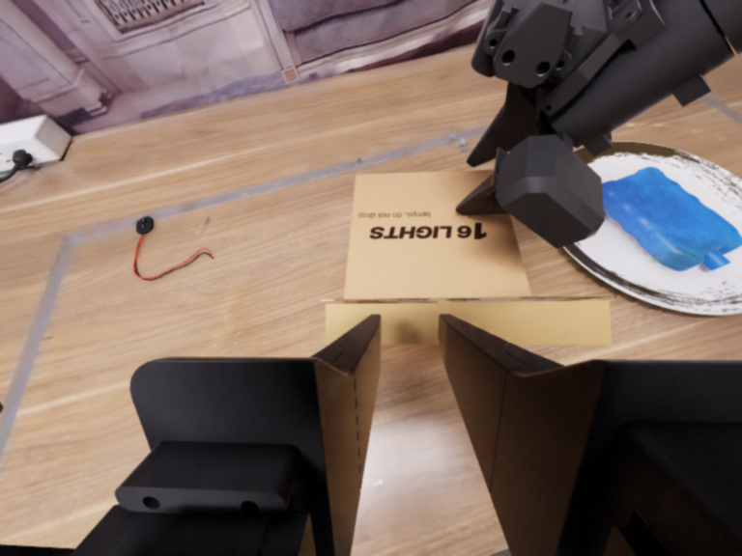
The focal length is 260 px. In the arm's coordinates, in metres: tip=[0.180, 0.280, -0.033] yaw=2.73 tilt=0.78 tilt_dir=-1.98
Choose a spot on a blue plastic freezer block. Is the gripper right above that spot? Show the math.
Blue plastic freezer block: at (652, 207)
Spot straight below the gripper: (406, 341)
Offset right in the image ≈ 0.302 m
Offset up in the image ≈ 0.188 m
Image right, in the arm's axes = (cos(yaw), sin(yaw)) = (cos(2.73), sin(2.73)) = (-0.916, 0.400)
Image up, in the arm's axes = (-sin(yaw), cos(yaw)) = (-0.400, -0.916)
Move = offset right · image right + offset up · image up = 0.302 · (-0.916, 0.400) + 0.188 · (-0.400, -0.916) = (-0.352, -0.051) m
Target = tip + move = (0.180, 0.280) + (-0.352, -0.051) = (-0.172, 0.229) m
Distance to move = √((-0.352)² + (-0.051)²) = 0.356 m
Lined up (within 0.02 m)? 0.356 ≥ 0.02, so no
